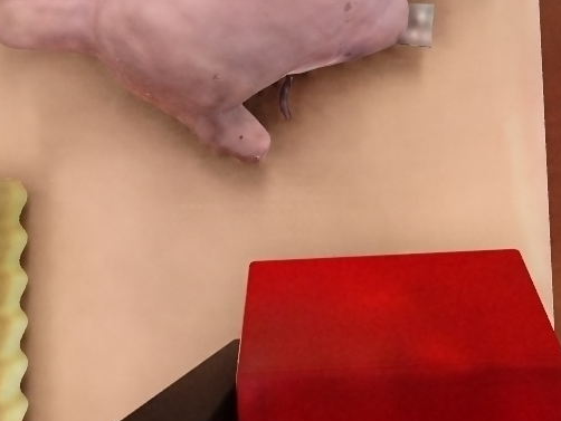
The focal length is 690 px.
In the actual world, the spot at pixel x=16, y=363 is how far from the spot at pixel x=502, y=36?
In the real scene, the spot at pixel x=16, y=363 and the spot at pixel x=502, y=36 are separated by 11.1 cm, point to point.
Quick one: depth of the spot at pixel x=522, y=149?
The spot at pixel x=522, y=149 has a depth from the camera of 13.1 cm.
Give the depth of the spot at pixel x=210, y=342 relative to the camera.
In camera coordinates, the spot at pixel x=210, y=342 has a depth of 13.7 cm.
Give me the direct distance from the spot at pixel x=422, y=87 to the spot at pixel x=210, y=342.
From the spot at pixel x=422, y=87 to the spot at pixel x=210, y=342 it is 6.5 cm.
